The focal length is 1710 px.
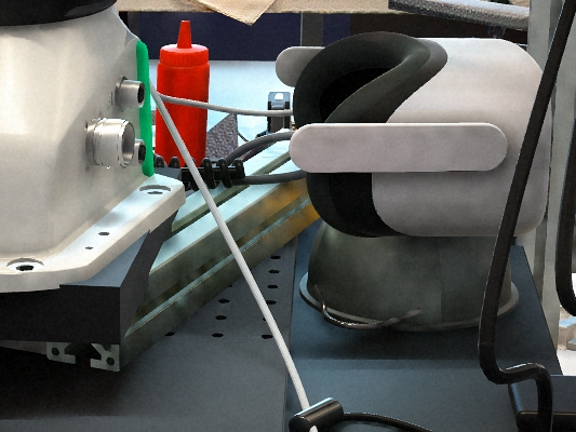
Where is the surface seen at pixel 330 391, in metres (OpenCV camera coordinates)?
(0.021, 0.087, 0.846)

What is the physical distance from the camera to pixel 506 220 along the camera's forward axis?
2.239 feet

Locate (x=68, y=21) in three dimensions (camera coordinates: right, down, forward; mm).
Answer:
(-106, -94, 828)

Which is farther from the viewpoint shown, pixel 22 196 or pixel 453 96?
pixel 453 96

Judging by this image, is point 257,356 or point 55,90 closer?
point 55,90

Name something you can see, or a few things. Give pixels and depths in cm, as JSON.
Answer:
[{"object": "headset", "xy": [420, 105], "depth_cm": 85.5}]

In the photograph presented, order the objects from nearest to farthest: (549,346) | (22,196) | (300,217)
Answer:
1. (22,196)
2. (549,346)
3. (300,217)

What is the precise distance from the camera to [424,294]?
925mm

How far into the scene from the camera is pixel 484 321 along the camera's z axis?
659 mm

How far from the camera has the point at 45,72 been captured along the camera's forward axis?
2.632ft

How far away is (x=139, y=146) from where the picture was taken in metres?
0.866

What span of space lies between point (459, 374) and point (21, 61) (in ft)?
0.888

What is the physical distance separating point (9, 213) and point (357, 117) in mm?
184

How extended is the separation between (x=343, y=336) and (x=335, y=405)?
0.393ft

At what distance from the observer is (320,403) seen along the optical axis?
0.799 m

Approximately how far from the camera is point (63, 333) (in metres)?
0.773

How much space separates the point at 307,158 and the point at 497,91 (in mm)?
106

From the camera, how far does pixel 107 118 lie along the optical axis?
2.774ft
